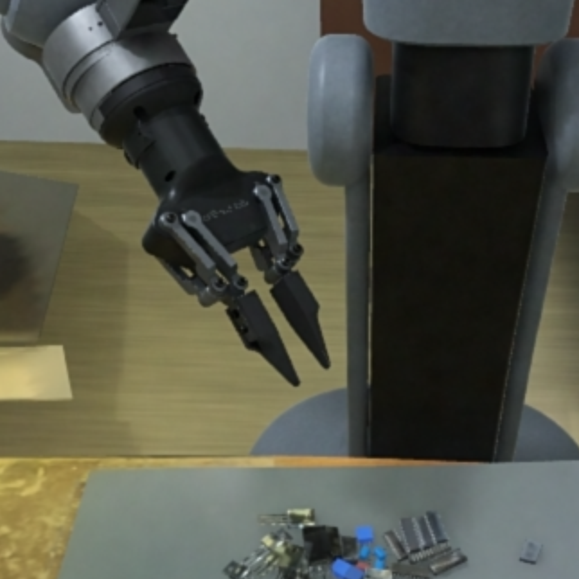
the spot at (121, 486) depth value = 0.599 m
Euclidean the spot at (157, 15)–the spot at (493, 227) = 0.400 m
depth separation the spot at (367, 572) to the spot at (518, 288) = 0.276 m
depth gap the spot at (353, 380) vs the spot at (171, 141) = 0.457 m
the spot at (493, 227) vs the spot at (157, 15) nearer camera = the spot at (157, 15)
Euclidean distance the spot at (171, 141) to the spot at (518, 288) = 0.445 m
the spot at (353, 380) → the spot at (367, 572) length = 0.420 m
